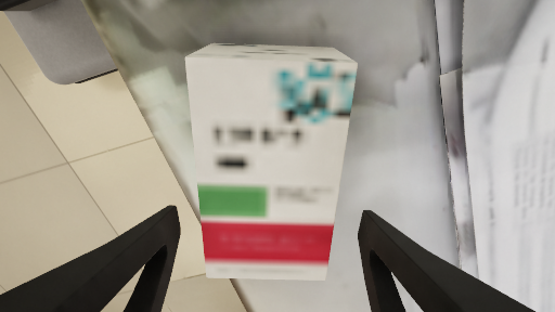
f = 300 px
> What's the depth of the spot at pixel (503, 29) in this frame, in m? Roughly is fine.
about 0.10 meters
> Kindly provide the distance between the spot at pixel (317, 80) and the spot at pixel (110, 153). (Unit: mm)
about 1072 millimeters
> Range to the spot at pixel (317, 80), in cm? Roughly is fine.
about 9 centimeters
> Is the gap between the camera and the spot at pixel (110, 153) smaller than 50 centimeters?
no
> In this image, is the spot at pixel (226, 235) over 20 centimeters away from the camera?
no
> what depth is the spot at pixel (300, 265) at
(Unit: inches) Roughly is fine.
about 5 inches
